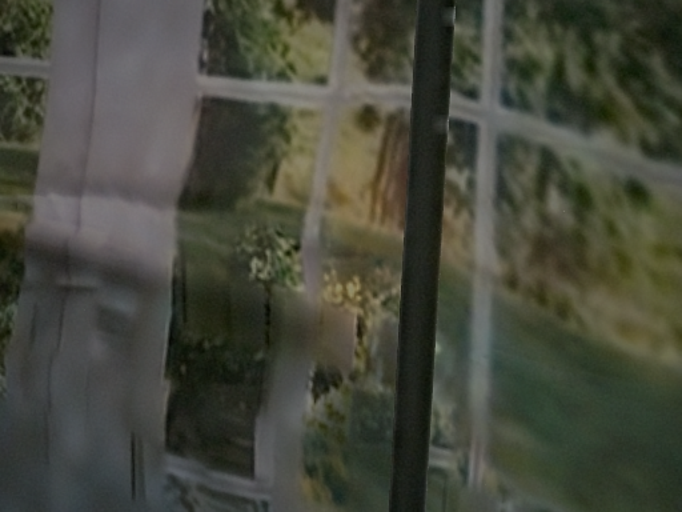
Along the camera's viewing axis, point (23, 252) is 2.01 m out.
Measured from the camera, point (408, 327) is 1.64 m away.
The camera sees point (340, 362) at a depth of 1.81 m.
Seen from the camera, point (137, 352) lies at a depth of 1.94 m.
The distance between the lens and point (323, 11) is 1.82 m.
Point (185, 283) lies at roughly 1.90 m from the camera.
Point (340, 362) and point (23, 252) are 0.32 m apart.
